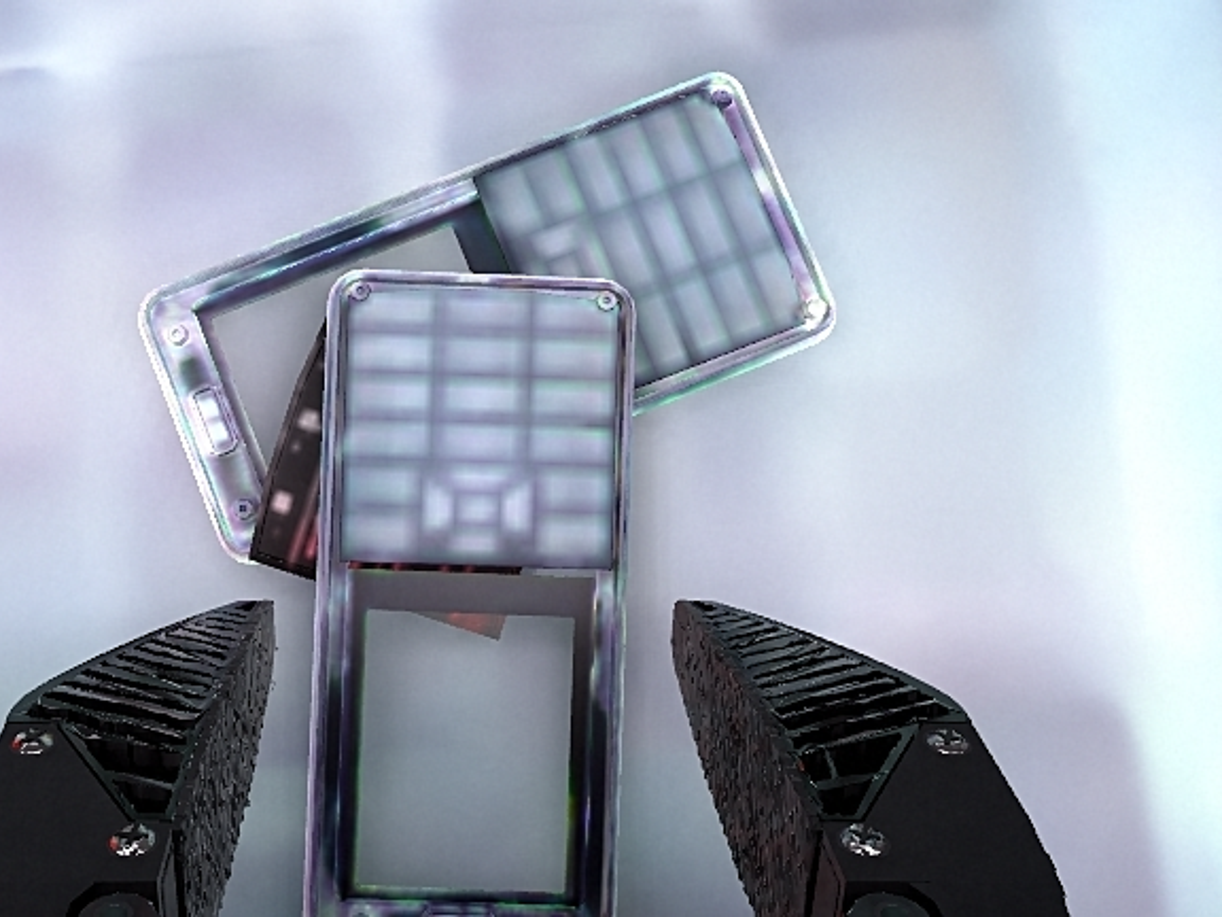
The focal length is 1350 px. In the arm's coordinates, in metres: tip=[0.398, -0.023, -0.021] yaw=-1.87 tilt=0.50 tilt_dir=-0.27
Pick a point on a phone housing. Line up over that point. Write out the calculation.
Phone housing: at (442, 767)
Spot straight below the gripper: (469, 603)
Error right in the image: about -0.005 m
Error up in the image: about -0.030 m
Image right, in the arm's axes = (cos(yaw), sin(yaw)) = (cos(-1.87), sin(-1.87)) = (-0.295, -0.956)
Image up, in the arm's axes = (-sin(yaw), cos(yaw)) = (0.956, -0.295)
Move = error right * image right + error up * image up = -0.005 * (-0.295, -0.956) + (-0.030) * (0.956, -0.295) = (-0.027, 0.014) m
New position = tip + move = (0.398, -0.023) + (-0.027, 0.014) = (0.371, -0.009) m
Length of the move = sqrt((-0.027)^2 + 0.014^2) = 0.030 m
Lined up to begin with (within 0.02 m)? 0.030 >= 0.02, so no
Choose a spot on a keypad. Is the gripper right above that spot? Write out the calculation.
Keypad: at (682, 209)
Spot straight below the gripper: (469, 603)
Error right in the image: about 0.041 m
Error up in the image: about 0.075 m
Image right, in the arm's axes = (cos(yaw), sin(yaw)) = (cos(-1.87), sin(-1.87)) = (-0.295, -0.956)
Image up, in the arm's axes = (-sin(yaw), cos(yaw)) = (0.956, -0.295)
Move = error right * image right + error up * image up = 0.041 * (-0.295, -0.956) + 0.075 * (0.956, -0.295) = (0.060, -0.061) m
New position = tip + move = (0.398, -0.023) + (0.060, -0.061) = (0.458, -0.084) m
Length of the move = sqrt(0.060^2 + (-0.061)^2) = 0.086 m
Lined up (within 0.02 m)? 0.086 >= 0.02, so no
